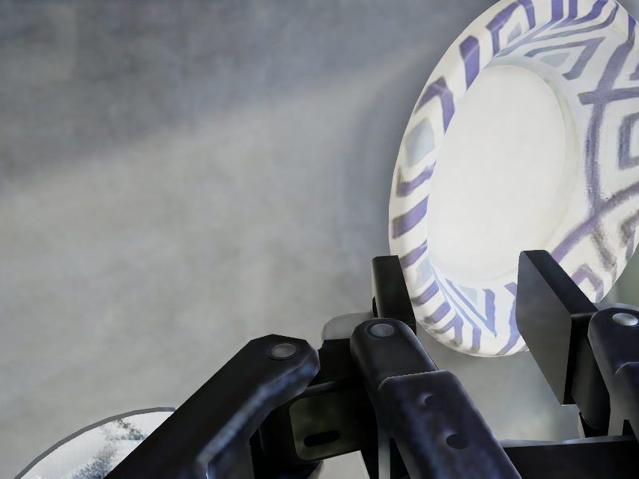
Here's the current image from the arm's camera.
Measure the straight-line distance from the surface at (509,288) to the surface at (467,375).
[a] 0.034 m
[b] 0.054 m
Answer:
[b] 0.054 m
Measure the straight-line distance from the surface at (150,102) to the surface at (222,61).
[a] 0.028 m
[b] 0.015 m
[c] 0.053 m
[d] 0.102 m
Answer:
[a] 0.028 m
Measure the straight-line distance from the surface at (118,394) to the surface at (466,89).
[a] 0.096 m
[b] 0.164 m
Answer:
[b] 0.164 m
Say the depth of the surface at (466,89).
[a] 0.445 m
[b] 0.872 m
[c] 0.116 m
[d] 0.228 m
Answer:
[d] 0.228 m
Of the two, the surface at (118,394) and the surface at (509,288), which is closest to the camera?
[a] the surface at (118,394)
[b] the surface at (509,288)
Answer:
[a] the surface at (118,394)
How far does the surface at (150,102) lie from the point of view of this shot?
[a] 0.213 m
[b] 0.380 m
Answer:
[a] 0.213 m
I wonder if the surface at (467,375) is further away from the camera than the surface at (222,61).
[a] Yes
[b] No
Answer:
[a] Yes
